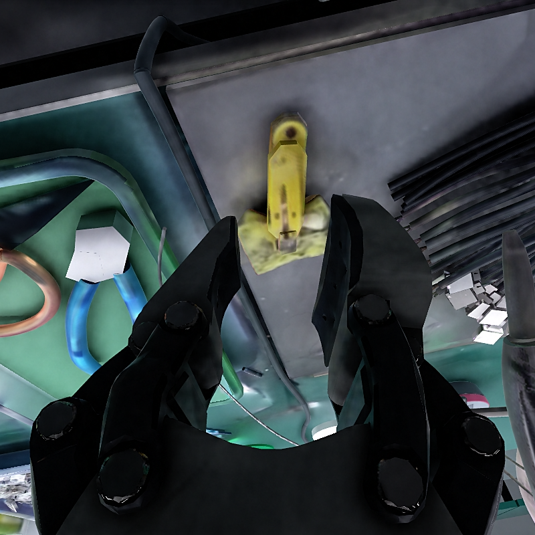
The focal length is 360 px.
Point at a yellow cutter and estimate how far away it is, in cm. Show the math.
Location: (291, 206)
Edges: (283, 254), (289, 111)
Span in pixels = √((289 - 283)² + (254 - 111)²) = 143 px
Real span ≈ 6.1 cm
Depth = focal length · real span / span in pixels = 360 · 6.1 / 143 = 15.4 cm
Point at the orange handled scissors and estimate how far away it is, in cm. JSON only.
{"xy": [7, 225], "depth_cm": 15.2}
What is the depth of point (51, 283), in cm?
18.0
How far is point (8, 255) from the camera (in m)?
0.160
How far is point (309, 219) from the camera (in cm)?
16.0
